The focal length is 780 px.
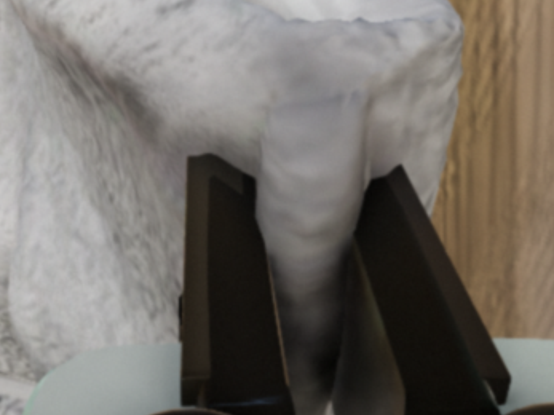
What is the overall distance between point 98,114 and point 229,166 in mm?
48

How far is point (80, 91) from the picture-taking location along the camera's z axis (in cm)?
11.9

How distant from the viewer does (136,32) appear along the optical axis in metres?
0.093

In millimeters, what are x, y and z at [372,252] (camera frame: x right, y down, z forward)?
(8, 4, 66)

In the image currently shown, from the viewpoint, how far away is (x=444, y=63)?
0.260 feet

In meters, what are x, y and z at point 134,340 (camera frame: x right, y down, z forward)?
(-0.026, 0.024, 0.142)

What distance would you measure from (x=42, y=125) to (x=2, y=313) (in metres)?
0.051

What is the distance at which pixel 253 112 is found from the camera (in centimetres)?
7.3

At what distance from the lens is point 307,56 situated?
0.233 feet

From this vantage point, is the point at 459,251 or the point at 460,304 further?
the point at 459,251

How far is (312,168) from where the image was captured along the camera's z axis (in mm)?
65

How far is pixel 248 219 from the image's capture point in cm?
6.9

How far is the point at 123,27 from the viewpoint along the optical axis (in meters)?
0.095

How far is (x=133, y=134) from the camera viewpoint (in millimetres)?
98

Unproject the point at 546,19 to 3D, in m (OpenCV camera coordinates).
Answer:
(0.069, -0.048, 0.207)

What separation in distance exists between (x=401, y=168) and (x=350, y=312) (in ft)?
0.057

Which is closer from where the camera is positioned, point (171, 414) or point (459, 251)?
point (171, 414)

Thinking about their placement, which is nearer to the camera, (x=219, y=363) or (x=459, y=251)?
(x=219, y=363)

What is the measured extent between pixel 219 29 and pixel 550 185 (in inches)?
6.35
